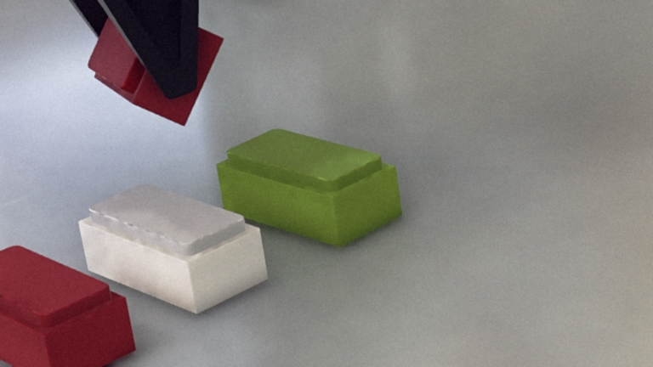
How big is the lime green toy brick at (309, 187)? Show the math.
Physical size ≈ 7.2 cm
Edges: (216, 163), (402, 211)
Size in pixels = √((402 - 216)² + (211 - 163)²) = 192 px
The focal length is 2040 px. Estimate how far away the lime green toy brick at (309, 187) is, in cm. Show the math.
Depth = focal length × physical size / size in pixels = 2040 × 7.2 / 192 = 76.5 cm
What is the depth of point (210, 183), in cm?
78.9
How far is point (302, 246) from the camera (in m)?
0.720
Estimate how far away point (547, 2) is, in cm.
93.9
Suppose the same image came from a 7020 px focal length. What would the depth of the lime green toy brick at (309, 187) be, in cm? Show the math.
Depth = focal length × physical size / size in pixels = 7020 × 7.2 / 192 = 263.2 cm
